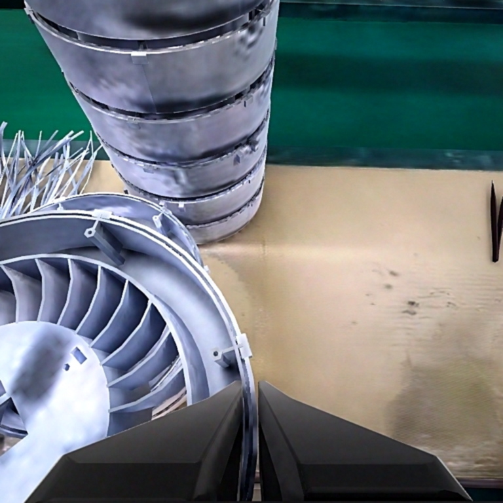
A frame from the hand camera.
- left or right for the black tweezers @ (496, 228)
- right
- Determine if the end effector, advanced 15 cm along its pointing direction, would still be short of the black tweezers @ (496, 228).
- yes
